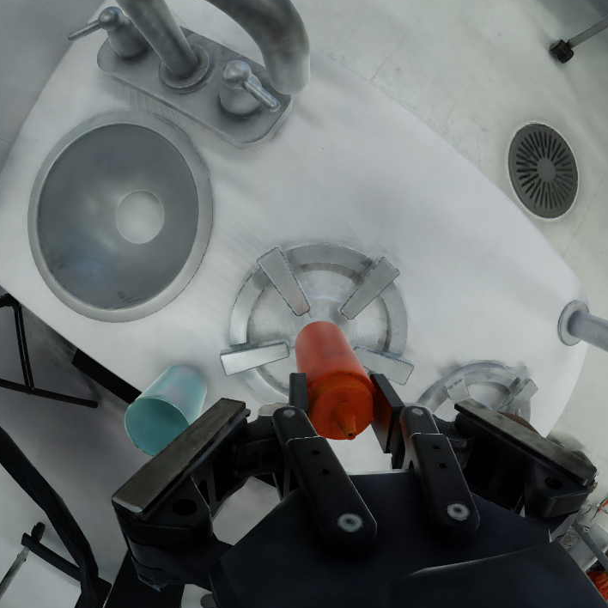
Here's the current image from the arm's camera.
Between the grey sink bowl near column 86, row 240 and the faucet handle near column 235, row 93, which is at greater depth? grey sink bowl
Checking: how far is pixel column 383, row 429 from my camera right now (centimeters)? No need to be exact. 14
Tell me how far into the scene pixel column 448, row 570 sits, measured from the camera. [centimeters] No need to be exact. 4
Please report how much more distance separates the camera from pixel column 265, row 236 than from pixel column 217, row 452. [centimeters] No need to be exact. 15
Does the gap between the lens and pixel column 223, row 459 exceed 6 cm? yes
